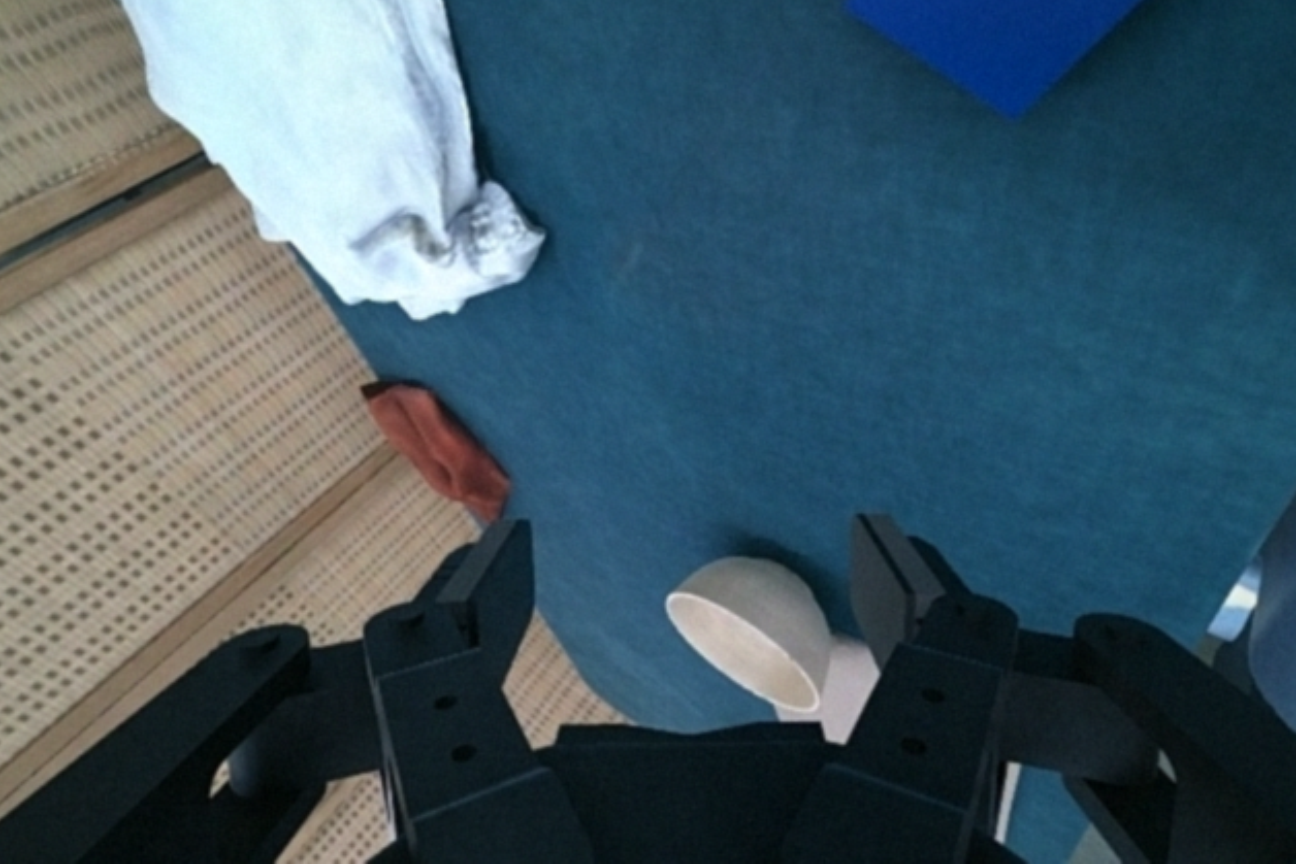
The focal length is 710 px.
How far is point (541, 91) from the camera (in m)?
0.309
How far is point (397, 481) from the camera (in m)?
1.140
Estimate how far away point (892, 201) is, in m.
0.244
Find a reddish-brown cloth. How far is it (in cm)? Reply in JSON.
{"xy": [452, 456], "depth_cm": 66.7}
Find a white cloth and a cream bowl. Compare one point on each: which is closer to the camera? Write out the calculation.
White cloth: pixel (331, 141), depth: about 35.5 cm
Cream bowl: pixel (737, 605), depth: about 43.0 cm
Depths: 35.5 < 43.0
Answer: white cloth
